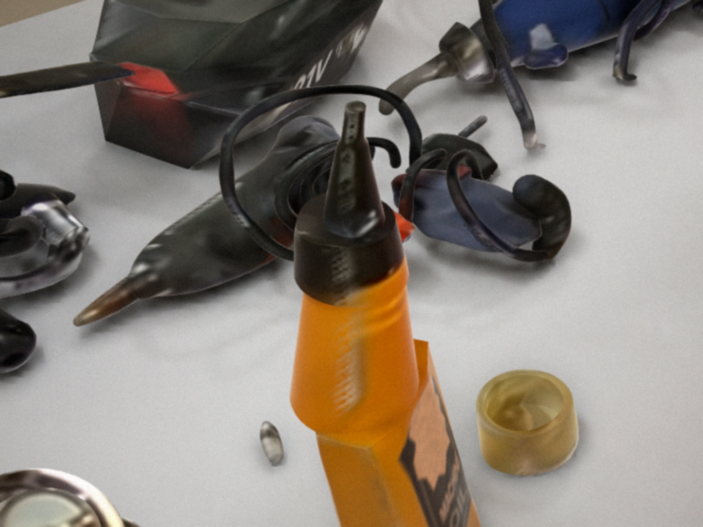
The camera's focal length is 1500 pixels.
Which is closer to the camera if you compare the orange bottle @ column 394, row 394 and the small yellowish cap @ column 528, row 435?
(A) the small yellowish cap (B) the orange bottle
(B) the orange bottle
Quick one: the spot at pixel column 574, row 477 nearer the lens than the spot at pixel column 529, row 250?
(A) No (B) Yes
(B) Yes
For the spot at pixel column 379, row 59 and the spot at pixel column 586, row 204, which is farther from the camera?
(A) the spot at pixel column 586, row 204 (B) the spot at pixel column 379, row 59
(B) the spot at pixel column 379, row 59
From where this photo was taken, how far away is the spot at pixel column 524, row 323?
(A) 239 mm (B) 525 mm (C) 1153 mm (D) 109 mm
(B) 525 mm
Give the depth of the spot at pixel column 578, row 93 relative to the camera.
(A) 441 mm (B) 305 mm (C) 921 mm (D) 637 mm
(D) 637 mm
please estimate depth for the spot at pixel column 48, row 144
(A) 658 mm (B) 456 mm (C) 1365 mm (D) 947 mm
(A) 658 mm
